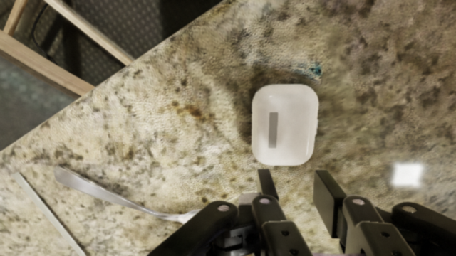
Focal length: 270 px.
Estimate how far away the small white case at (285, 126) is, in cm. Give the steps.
Physical span ≈ 5.8 cm
Opposite edges: (285, 83), (285, 165)
Apparent span = 165 - 83 = 82 px
Distance = focal length · physical span / apparent span = 270 · 5.8 / 82 = 19.1 cm
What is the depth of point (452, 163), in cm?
21.0
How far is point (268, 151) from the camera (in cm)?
19.0
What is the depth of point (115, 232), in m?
0.257
